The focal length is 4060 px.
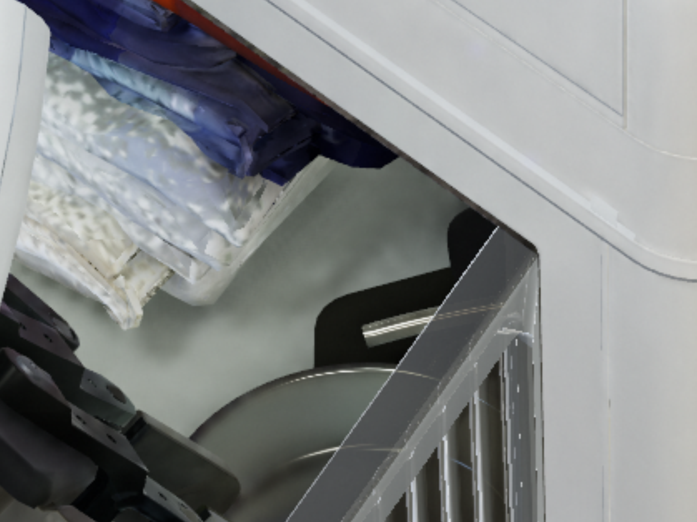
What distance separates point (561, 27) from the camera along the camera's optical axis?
2.134 feet

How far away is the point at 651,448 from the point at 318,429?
288 mm

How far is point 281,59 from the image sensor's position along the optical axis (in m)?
0.73

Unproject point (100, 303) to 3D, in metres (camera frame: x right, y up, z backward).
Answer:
(-0.063, -0.011, -1.031)

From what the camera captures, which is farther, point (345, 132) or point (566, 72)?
point (345, 132)

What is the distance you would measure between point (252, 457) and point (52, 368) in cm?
18.1

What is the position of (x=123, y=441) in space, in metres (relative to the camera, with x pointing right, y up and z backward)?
(-0.044, -0.035, -0.790)

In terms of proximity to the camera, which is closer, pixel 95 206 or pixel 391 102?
pixel 391 102

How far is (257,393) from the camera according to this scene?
38.23 inches

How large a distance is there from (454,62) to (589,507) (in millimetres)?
95

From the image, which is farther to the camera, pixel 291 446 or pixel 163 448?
pixel 291 446

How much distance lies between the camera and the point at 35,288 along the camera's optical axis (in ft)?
3.40

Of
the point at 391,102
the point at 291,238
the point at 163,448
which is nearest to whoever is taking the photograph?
the point at 391,102

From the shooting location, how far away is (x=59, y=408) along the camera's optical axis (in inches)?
30.18

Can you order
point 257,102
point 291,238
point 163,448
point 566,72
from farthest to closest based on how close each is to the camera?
point 291,238
point 257,102
point 163,448
point 566,72

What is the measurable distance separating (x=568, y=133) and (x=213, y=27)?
0.27m

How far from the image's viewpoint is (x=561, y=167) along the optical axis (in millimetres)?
673

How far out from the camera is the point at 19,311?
32.58 inches

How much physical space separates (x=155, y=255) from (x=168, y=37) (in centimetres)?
6.2

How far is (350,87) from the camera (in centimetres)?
71.5

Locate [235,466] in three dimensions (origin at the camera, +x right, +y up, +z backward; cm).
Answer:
(-2.7, -4.9, -97.5)

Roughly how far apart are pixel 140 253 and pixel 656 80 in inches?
14.60

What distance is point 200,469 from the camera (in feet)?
2.78
